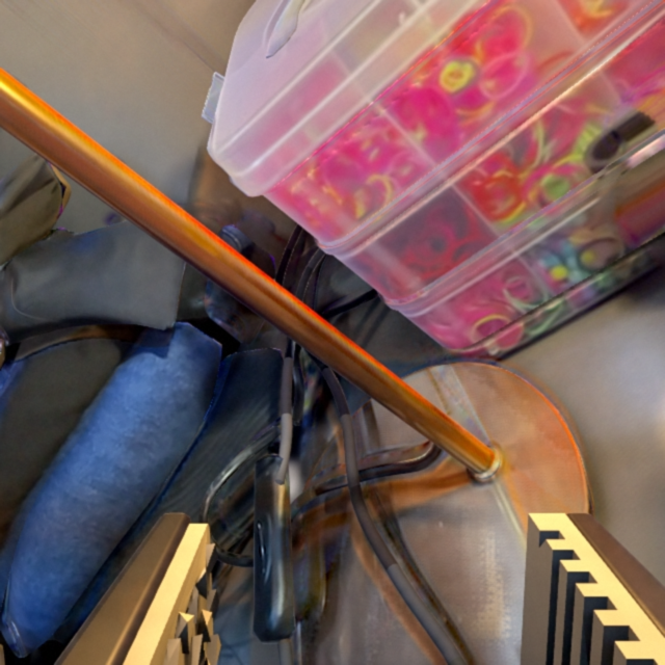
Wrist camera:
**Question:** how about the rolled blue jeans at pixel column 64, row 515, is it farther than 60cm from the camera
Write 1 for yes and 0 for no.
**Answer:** 0

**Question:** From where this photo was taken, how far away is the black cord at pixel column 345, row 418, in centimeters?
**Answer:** 28.1cm.

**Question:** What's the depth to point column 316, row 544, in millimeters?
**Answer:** 276mm.

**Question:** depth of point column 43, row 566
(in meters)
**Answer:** 0.287m.

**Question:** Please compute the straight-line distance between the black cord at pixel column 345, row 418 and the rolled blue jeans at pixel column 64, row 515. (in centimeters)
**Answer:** 13.4cm.

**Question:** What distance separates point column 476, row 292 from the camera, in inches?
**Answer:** 10.2in.

